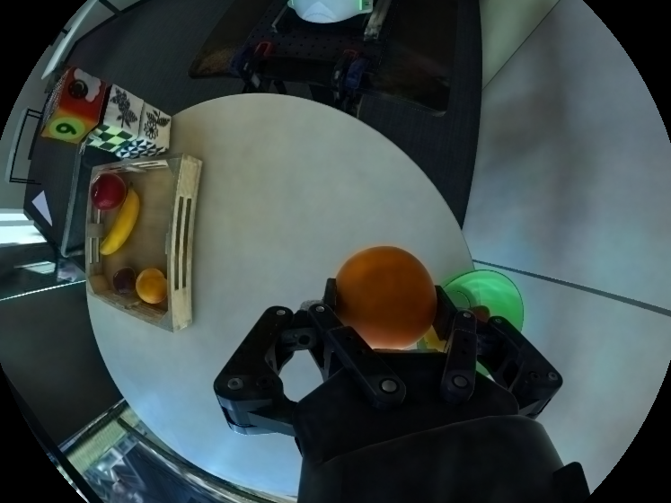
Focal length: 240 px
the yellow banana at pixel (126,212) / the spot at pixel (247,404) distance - 456 millimetres
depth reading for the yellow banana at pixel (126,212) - 325 millimetres
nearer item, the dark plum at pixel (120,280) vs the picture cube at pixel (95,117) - the picture cube
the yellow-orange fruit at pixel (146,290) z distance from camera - 308 millimetres
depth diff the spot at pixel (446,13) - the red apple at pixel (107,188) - 51 millimetres
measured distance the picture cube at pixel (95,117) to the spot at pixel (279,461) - 705 millimetres
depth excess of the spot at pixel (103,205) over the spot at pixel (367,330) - 175 millimetres
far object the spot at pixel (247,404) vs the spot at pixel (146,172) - the spot at pixel (146,172)
